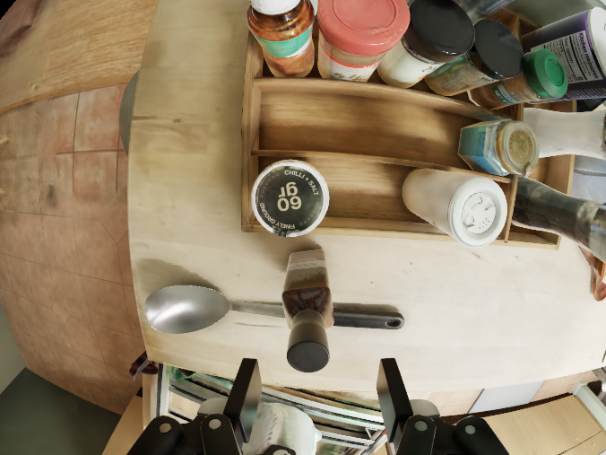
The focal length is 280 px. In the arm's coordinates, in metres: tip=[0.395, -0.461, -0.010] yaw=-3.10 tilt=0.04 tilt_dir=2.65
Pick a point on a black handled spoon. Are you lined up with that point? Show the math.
Black handled spoon: pixel (184, 315)
Spot straight below the gripper: (316, 296)
Offset right in the image ≈ -0.160 m
Offset up in the image ≈ -0.072 m
Image right, in the arm's axes = (cos(yaw), sin(yaw)) = (cos(-3.10), sin(-3.10)) = (-0.999, -0.042)
Image up, in the arm's axes = (-sin(yaw), cos(yaw)) = (0.042, -0.999)
Move = offset right × image right + offset up × image up = -0.160 × (-0.999, -0.042) + (-0.072) × (0.042, -0.999) = (0.157, 0.079) m
New position = tip + move = (0.395, -0.461) + (0.157, 0.079) = (0.552, -0.382) m
Length of the move = √(0.157² + 0.079²) = 0.176 m
Lined up (within 0.02 m)? 0.176 ≥ 0.02, so no
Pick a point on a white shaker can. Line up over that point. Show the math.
White shaker can: pixel (475, 224)
Spot straight below the gripper: (316, 296)
Offset right in the image ≈ 0.109 m
Offset up in the image ≈ 0.061 m
Image right, in the arm's axes = (cos(yaw), sin(yaw)) = (cos(-3.10), sin(-3.10)) = (-0.999, -0.042)
Image up, in the arm's axes = (-sin(yaw), cos(yaw)) = (0.042, -0.999)
Move = offset right × image right + offset up × image up = 0.109 × (-0.999, -0.042) + 0.061 × (0.042, -0.999) = (-0.106, -0.066) m
New position = tip + move = (0.395, -0.461) + (-0.106, -0.066) = (0.289, -0.527) m
Length of the move = √((-0.106)² + (-0.066)²) = 0.125 m
Lined up before moving (within 0.02 m)? 0.125 ≥ 0.02, so no
